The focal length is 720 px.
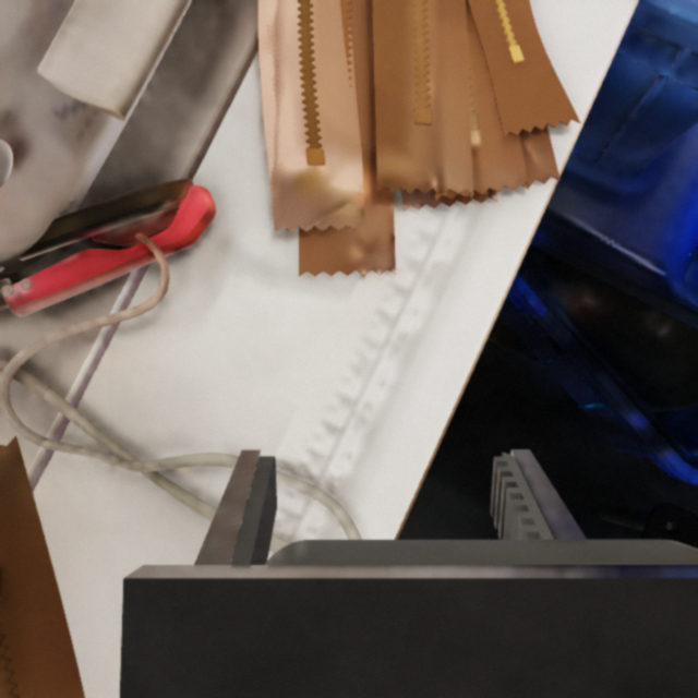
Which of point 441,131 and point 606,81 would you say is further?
point 606,81

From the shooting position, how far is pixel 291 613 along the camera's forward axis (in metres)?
0.02

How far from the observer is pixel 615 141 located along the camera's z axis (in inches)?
18.05

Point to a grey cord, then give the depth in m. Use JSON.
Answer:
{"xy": [40, 344], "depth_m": 0.227}

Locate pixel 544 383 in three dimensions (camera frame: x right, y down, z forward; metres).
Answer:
(0.268, 0.047, 0.990)

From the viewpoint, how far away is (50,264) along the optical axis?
9.39 inches

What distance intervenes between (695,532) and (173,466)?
22.16 inches

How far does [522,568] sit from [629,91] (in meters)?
0.45

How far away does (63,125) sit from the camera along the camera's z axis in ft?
0.70

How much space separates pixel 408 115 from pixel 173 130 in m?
0.08

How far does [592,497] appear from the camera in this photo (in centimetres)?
96.6

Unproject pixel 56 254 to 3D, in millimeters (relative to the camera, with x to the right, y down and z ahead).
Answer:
(-97, -31, 239)

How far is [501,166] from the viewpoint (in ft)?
0.76

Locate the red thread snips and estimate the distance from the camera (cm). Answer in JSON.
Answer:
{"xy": [117, 221], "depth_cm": 23.2}

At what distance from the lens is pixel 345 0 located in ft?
0.80

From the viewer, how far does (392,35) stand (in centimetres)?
23.4

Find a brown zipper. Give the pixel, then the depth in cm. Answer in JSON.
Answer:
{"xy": [497, 24], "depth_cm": 23.7}

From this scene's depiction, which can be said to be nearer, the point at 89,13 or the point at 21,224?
the point at 89,13

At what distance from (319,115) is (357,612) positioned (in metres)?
0.23

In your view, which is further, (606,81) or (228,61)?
(606,81)
